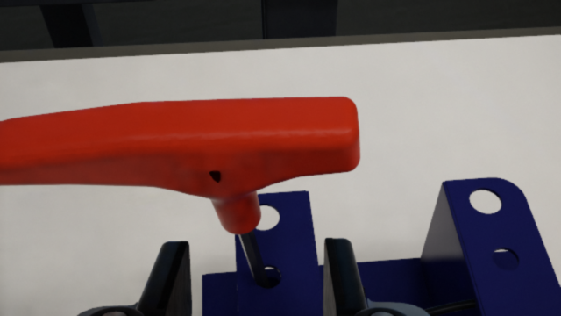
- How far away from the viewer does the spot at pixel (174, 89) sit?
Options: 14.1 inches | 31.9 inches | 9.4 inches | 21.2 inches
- 14.1 inches
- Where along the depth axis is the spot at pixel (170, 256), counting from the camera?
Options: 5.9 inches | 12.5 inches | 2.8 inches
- 5.9 inches
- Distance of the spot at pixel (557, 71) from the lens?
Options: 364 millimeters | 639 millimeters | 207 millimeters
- 364 millimeters
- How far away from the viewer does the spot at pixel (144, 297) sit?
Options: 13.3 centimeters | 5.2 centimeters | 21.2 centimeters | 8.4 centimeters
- 13.3 centimeters
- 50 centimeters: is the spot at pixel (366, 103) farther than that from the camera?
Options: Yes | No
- No
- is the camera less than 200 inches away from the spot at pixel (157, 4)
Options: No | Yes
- Yes
